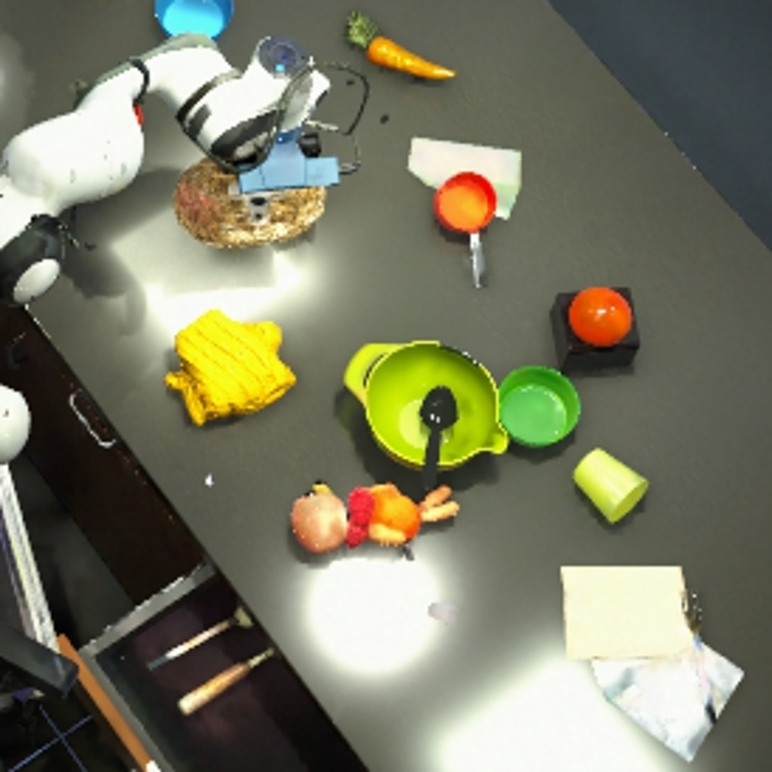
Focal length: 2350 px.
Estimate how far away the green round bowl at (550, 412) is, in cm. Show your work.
Real size ~ 11.7 cm
Edges: (539, 366), (539, 447)
Size in pixels = 447 - 366 = 81 px
Distance = focal length * real size / size in pixels = 2350 * 11.7 / 81 = 339.4 cm
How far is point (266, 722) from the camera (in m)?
3.31
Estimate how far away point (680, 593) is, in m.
3.27
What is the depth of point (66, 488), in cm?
407.7
